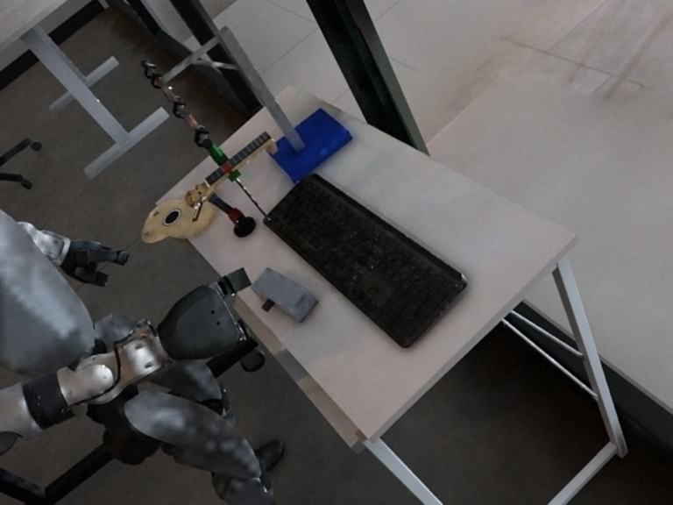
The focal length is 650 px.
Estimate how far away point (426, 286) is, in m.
0.915
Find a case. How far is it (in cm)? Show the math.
Pixel: (293, 294)
Endpoints: (277, 309), (292, 279)
Size in the image = √((292 − 277)² + (309 − 279)²) = 34 px
Real size ≈ 5.3 cm
Distance from the camera = focal length × real size / size in the image = 650 × 5.3 / 34 = 101.3 cm
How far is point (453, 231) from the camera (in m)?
0.978
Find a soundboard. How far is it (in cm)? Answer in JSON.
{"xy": [180, 217], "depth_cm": 131.1}
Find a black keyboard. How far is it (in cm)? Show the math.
Pixel: (374, 268)
Endpoints: (334, 286), (390, 224)
Size in the image = √((390 − 334)² + (286 − 224)²) = 84 px
Real size ≈ 13.1 cm
Distance from the camera = focal length × real size / size in the image = 650 × 13.1 / 84 = 101.4 cm
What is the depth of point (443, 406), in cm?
163.5
